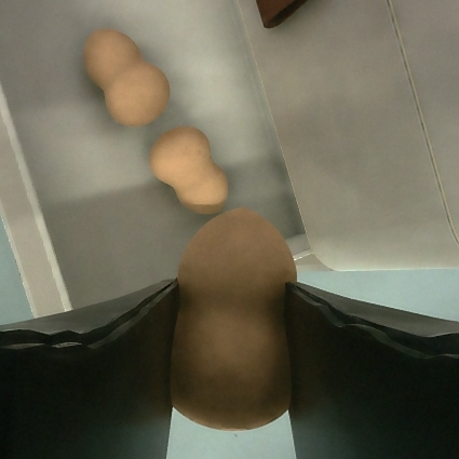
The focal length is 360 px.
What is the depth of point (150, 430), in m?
0.064
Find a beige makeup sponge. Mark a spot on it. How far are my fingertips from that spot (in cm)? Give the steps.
Where the fingertips would meet: pixel (226, 273), depth ≈ 10.4 cm
Beige makeup sponge: pixel (229, 388), depth ≈ 7.9 cm
Ahead = object depth - fingertip depth = 7.9 - 10.4 = -2.5 cm
Right of the fingertips ≈ 0.0 cm
Down from the fingertips ≈ 2.2 cm
Straight-line distance = √(ahead² + right² + down²) = √((-2.5)² + 0.0² + 2.2²) = 3.3 cm
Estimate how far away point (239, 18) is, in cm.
27.2
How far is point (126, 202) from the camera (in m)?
0.223
